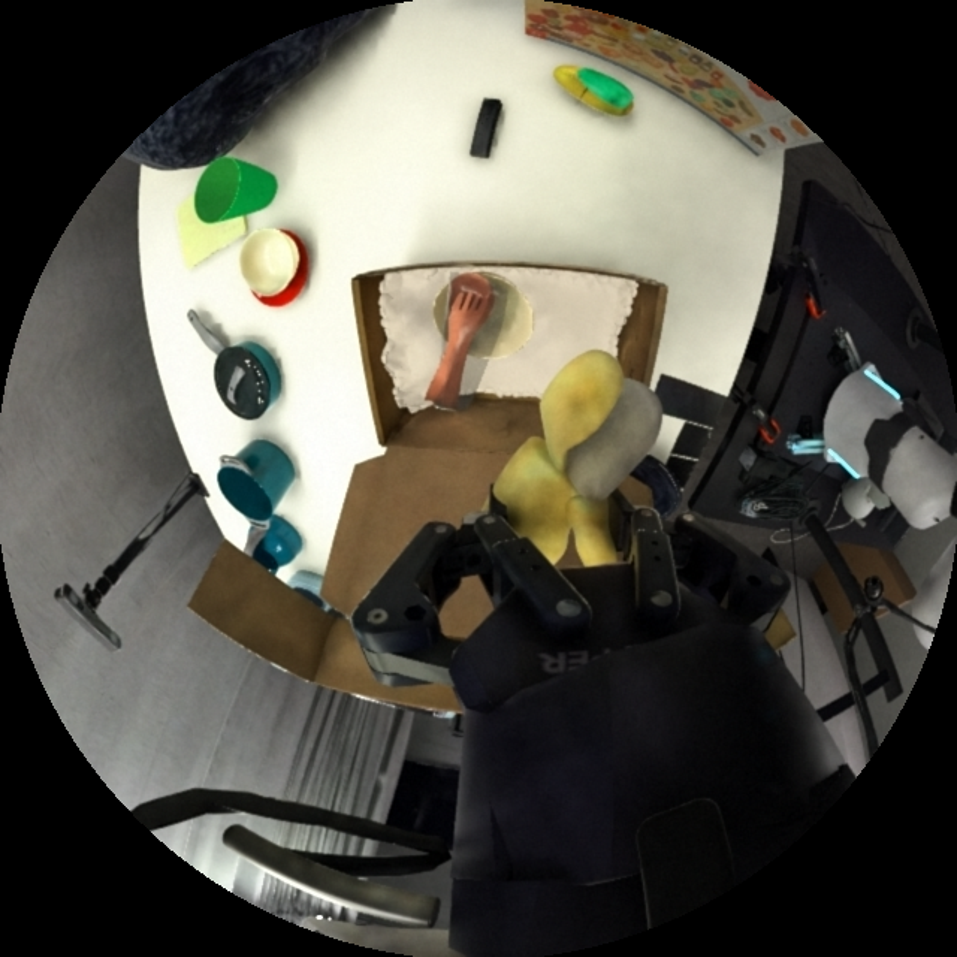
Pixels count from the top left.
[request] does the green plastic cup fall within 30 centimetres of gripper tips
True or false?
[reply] False.
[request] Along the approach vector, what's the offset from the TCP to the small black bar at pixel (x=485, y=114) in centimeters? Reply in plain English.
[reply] Along the tool axis, the small black bar at pixel (x=485, y=114) sits beyond the tool tip by 12.8 centimetres.
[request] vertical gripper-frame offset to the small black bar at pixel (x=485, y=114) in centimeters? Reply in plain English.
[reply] The TCP, moving up or down in the tool frame to center on the small black bar at pixel (x=485, y=114), needs to go 31.9 centimetres up.
